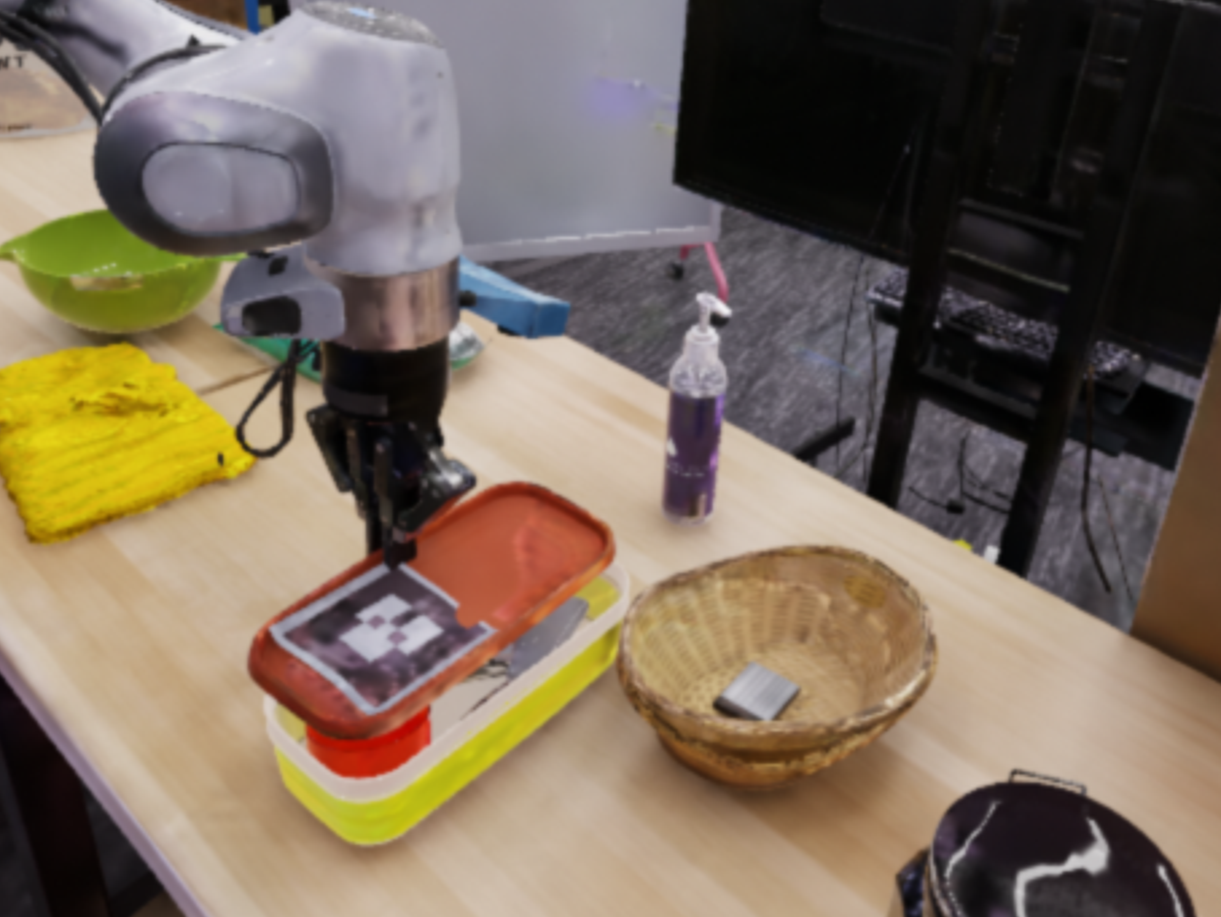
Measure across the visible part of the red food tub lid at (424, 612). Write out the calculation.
Real size ~ 24.2 cm
Endpoints: (283, 707), (582, 508)
Apparent size = sqrt((582 - 283)**2 + (707 - 508)**2) = 359 px
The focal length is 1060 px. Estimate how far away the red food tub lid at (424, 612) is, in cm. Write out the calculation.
Distance from the camera = focal length * real size / apparent size = 1060 * 24.2 / 359 = 71.5 cm
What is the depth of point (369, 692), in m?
0.604
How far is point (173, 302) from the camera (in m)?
1.082
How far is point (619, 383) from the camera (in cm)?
112.3
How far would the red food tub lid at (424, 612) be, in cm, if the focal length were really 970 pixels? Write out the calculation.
Distance from the camera = focal length * real size / apparent size = 970 * 24.2 / 359 = 65.4 cm
